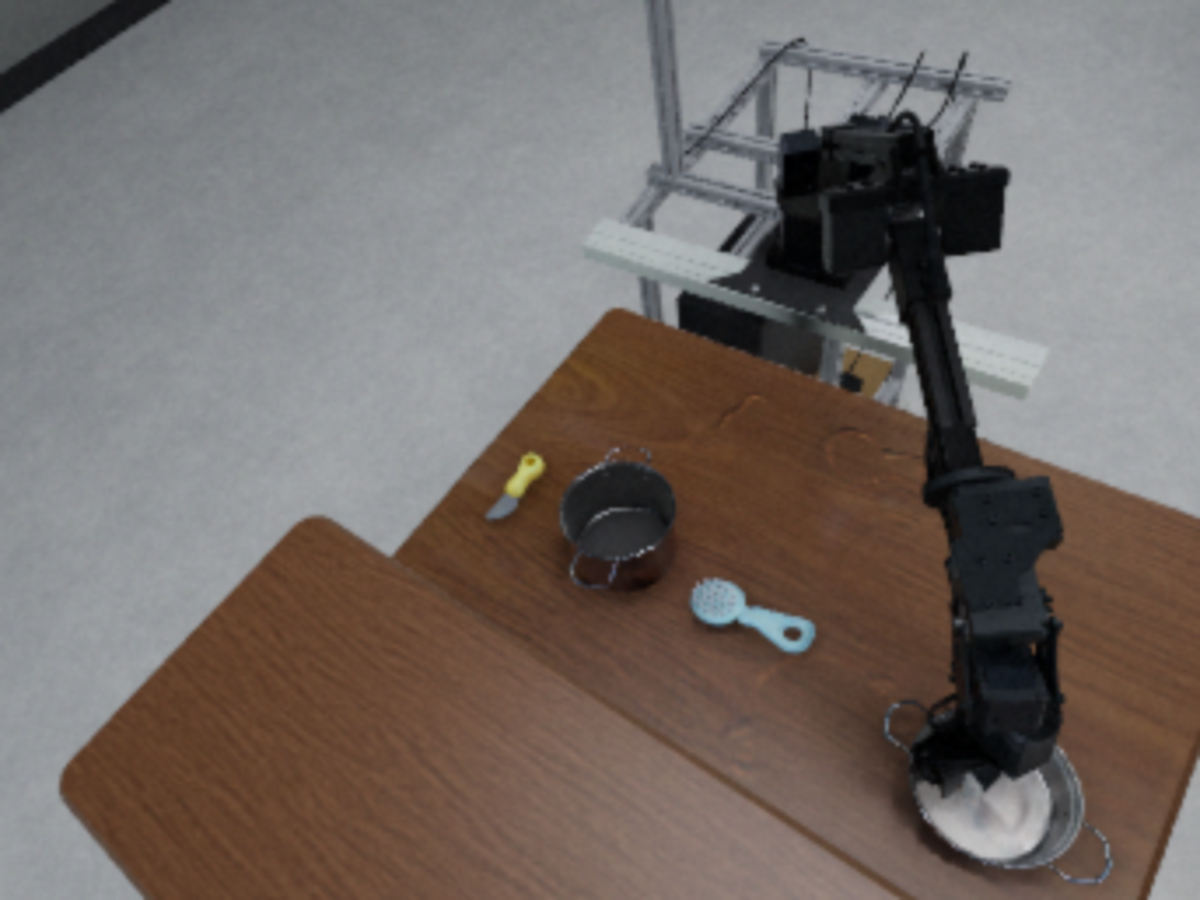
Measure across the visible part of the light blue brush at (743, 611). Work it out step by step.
True span ~ 9.9 cm
Endpoints: (693, 593), (814, 636)
Apparent span = sqrt((814 - 693)**2 + (636 - 593)**2) = 128 px
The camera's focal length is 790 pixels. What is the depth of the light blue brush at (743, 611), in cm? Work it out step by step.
Distance = focal length * true span / apparent span = 790 * 9.9 / 128 = 61.1 cm
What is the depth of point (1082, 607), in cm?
59.5
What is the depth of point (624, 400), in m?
0.795
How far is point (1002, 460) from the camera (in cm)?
67.6
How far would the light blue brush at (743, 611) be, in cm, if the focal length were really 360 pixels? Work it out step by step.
Distance = focal length * true span / apparent span = 360 * 9.9 / 128 = 27.8 cm
